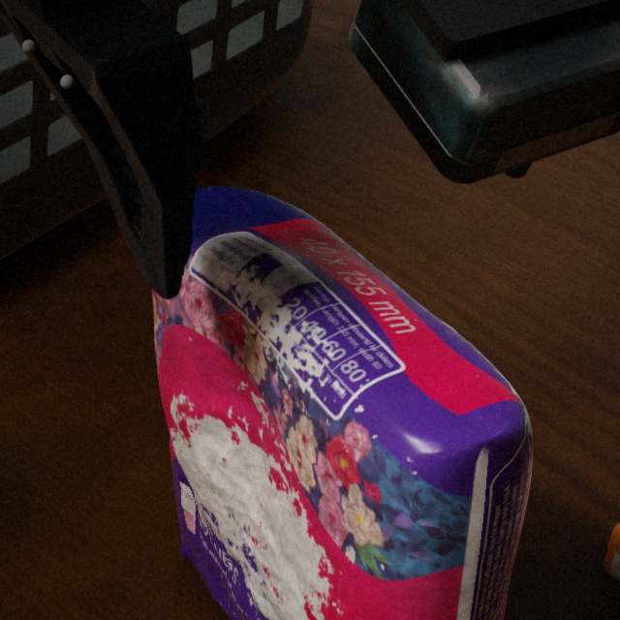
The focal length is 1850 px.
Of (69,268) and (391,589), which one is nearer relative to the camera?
(391,589)

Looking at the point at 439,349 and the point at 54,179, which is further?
the point at 54,179

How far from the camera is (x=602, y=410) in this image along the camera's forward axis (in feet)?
2.065

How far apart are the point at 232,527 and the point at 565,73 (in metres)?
0.203

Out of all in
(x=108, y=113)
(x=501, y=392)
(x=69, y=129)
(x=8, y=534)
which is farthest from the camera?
(x=69, y=129)

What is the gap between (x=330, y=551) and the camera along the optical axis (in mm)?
442

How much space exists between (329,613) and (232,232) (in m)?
0.101

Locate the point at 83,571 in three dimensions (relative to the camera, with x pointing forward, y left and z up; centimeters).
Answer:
(55.0, 6.7, -7.8)

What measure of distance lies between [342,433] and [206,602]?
13.4 cm

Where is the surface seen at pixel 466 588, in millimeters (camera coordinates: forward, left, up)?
(433, -37, -65)

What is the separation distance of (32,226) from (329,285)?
25.9 cm

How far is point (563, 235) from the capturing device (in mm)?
732

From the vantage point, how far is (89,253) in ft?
2.327

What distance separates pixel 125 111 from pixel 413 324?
4.34 inches

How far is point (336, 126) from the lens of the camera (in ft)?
2.653

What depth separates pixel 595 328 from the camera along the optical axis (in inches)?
26.52

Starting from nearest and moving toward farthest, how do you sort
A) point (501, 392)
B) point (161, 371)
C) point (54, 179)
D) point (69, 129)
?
point (501, 392) → point (161, 371) → point (54, 179) → point (69, 129)

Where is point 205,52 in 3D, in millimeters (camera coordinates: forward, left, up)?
(804, 45, 112)

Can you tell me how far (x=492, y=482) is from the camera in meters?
0.419

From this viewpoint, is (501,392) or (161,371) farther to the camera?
(161,371)

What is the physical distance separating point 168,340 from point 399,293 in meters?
0.070

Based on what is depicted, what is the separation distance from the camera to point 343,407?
42.5cm

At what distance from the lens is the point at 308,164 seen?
30.61 inches
